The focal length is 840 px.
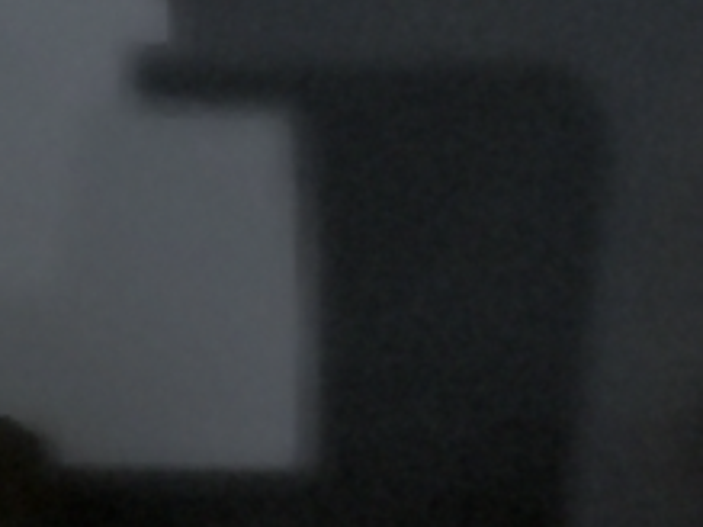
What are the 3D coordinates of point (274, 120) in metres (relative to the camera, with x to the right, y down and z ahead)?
(-0.006, -0.011, 0.065)

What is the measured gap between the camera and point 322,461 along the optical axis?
0.076 m

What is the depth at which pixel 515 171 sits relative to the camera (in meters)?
0.064

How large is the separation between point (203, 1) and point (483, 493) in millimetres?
47

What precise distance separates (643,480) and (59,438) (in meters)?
0.053

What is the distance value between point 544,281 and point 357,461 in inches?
0.93

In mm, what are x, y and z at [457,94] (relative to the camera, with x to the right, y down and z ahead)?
(8, -13, 63)

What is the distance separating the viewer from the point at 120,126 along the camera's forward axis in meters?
0.067

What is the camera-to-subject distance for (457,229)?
0.218ft

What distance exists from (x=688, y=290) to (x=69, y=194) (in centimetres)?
5.0

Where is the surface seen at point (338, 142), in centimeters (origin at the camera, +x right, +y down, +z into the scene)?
(-0.1, -0.9, 6.5)

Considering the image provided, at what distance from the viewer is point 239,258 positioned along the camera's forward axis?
0.069m

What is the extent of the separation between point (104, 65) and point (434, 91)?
2.5 centimetres

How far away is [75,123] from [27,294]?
0.051 feet

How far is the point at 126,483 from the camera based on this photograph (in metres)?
0.079

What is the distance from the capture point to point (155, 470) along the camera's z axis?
0.078m

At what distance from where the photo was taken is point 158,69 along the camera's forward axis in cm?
6.5

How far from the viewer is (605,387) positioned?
7.0cm
